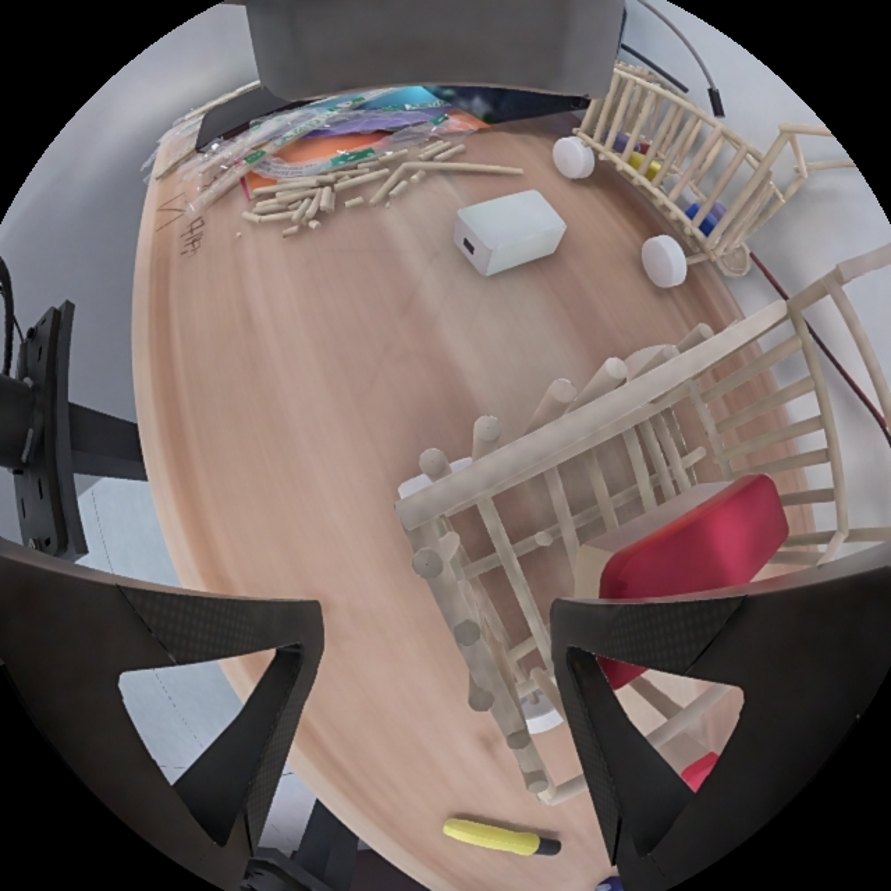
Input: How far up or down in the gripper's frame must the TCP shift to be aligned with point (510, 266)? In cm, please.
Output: 13.8 centimetres up
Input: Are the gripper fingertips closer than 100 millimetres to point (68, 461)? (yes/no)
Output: No
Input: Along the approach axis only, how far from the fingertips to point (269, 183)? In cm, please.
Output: 7.6 centimetres
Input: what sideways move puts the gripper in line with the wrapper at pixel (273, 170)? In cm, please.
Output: 11.2 centimetres to the left
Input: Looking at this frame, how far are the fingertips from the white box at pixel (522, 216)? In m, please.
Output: 0.173 metres
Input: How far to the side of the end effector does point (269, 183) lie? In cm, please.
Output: 11.4 centimetres to the left
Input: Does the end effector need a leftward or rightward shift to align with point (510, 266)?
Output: Right
